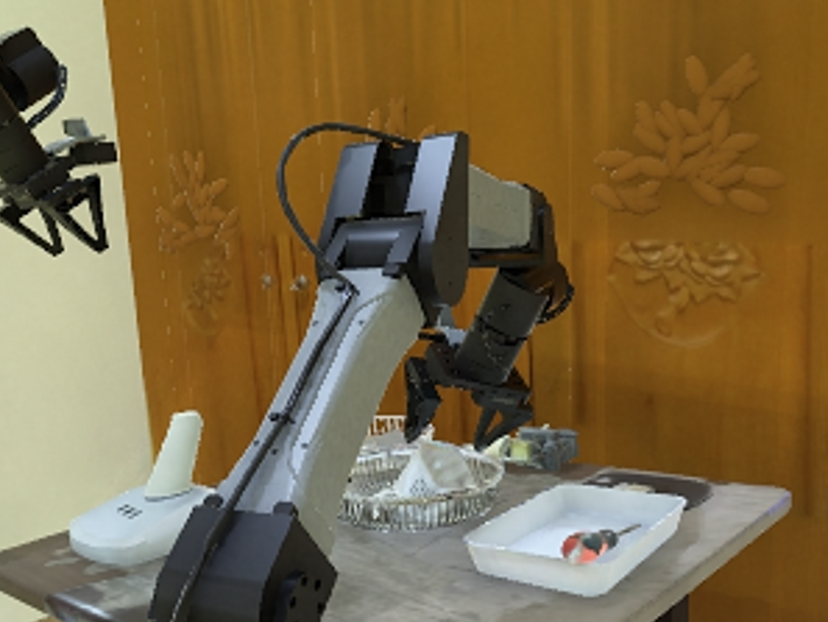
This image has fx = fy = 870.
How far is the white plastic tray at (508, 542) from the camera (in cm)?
82.7
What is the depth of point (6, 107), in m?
0.910
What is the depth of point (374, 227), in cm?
59.9
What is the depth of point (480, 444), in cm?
94.7
